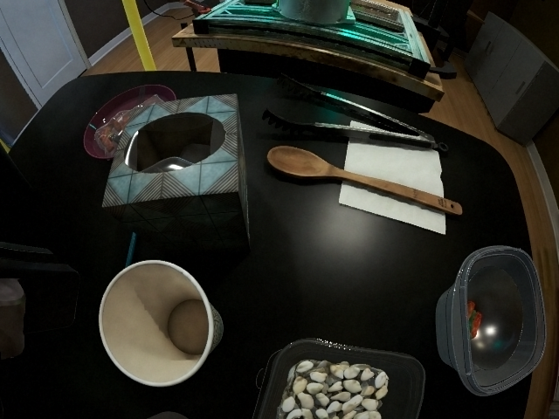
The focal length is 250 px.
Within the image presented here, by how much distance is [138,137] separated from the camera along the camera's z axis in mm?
223

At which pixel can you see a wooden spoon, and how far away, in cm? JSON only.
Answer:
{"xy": [280, 155], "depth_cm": 33.5}

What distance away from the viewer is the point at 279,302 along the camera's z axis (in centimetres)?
25.7

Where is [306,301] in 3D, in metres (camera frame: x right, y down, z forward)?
(0.029, 0.100, 0.258)

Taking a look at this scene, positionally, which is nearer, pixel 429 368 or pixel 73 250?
pixel 429 368

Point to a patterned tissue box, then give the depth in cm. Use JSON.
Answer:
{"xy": [189, 216], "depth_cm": 19.0}

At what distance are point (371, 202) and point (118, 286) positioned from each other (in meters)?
0.30

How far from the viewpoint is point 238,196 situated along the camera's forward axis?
172 mm

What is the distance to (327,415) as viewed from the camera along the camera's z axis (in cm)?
17.3

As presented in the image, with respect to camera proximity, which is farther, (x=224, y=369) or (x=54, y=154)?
(x=54, y=154)

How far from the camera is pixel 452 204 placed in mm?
309

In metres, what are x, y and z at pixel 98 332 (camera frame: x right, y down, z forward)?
(-0.223, 0.151, 0.223)

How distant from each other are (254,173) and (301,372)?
24.8 cm

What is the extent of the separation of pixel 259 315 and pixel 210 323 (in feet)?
0.39

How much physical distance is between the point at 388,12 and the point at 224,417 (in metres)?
1.00

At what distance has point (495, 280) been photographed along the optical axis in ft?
0.73

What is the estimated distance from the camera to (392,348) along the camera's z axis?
23.2 cm

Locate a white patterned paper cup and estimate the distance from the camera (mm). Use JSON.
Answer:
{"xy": [169, 323], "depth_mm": 229}

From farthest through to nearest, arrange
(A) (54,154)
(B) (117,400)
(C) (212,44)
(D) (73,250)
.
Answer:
(C) (212,44) → (A) (54,154) → (D) (73,250) → (B) (117,400)

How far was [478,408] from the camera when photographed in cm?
17.9
